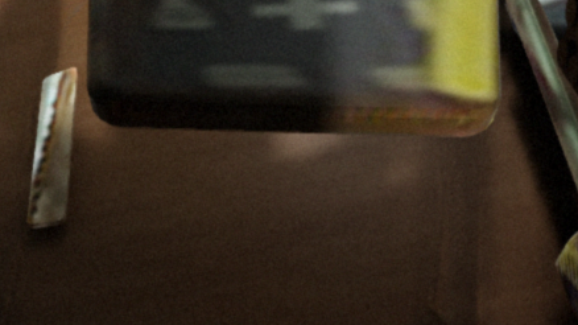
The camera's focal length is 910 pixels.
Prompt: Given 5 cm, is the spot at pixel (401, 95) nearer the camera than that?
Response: No

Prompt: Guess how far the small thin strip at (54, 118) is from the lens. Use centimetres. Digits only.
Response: 15.3

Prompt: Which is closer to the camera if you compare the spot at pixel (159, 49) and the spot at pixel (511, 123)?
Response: spot at pixel (159, 49)

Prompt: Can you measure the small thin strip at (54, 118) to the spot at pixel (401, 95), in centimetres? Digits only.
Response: 8.0

